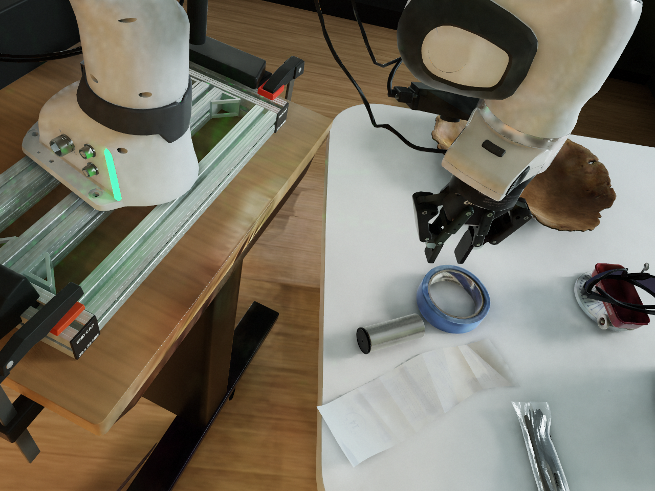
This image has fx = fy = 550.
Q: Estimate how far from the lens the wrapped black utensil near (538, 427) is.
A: 64.9 cm
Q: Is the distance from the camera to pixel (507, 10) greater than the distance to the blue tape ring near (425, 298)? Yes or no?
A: no
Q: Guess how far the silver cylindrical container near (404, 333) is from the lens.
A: 68.6 cm
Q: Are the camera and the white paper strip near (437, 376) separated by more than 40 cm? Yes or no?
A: yes
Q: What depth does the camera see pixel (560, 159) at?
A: 96.5 cm
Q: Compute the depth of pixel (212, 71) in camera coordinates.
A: 90.3 cm
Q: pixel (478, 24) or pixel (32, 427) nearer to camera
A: pixel (478, 24)
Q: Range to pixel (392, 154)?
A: 94.2 cm
